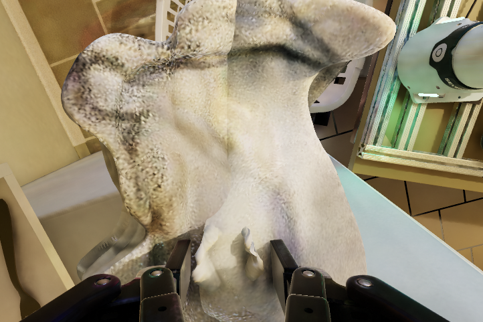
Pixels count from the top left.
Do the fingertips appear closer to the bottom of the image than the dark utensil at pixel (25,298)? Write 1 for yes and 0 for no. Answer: 0
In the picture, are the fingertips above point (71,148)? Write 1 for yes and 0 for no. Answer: 0
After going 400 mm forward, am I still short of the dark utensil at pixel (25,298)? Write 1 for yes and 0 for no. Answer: 0
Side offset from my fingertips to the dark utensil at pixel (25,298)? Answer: Left by 236 mm
